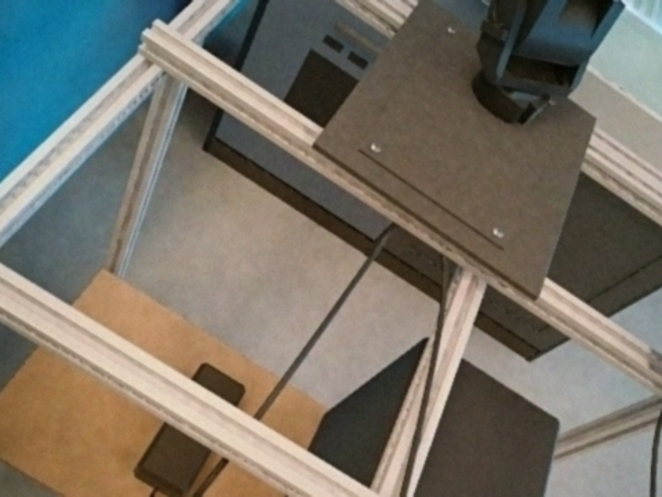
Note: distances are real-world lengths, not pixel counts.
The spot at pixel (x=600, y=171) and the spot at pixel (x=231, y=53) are 88 centimetres apart.
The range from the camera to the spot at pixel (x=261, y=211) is 119 centimetres.
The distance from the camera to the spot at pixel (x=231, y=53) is 133 centimetres.
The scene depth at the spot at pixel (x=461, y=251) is 51 centimetres.
